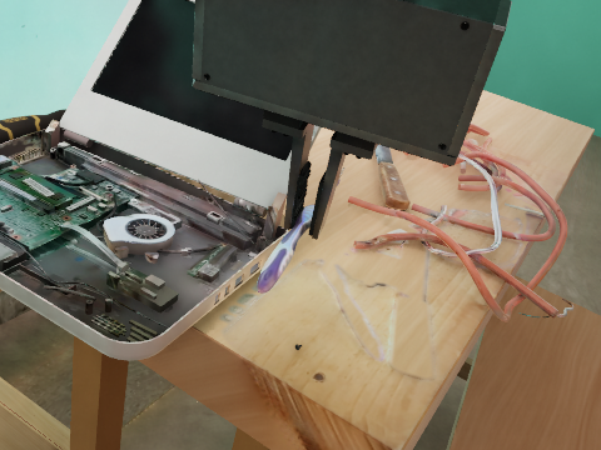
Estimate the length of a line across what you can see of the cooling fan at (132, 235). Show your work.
Actual span: about 5.6 cm
Edge pixels: (103, 231), (172, 241)
Span in pixels = sqrt((172 - 103)^2 + (241 - 231)^2) = 70 px
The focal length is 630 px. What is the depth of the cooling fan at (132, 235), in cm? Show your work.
Distance = focal length * actual span / span in pixels = 630 * 5.6 / 70 = 50.4 cm
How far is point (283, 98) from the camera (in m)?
0.369
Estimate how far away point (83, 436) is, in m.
0.698
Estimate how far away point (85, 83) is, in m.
0.639
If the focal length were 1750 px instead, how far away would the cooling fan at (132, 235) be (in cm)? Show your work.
Distance = focal length * actual span / span in pixels = 1750 * 5.6 / 70 = 140.0 cm
